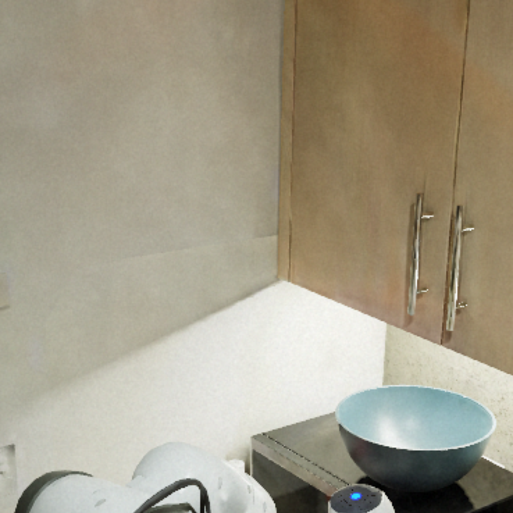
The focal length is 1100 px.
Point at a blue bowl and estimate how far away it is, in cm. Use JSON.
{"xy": [416, 459], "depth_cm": 187.7}
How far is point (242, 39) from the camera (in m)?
1.917
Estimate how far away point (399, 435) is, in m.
2.128
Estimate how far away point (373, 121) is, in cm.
183.8
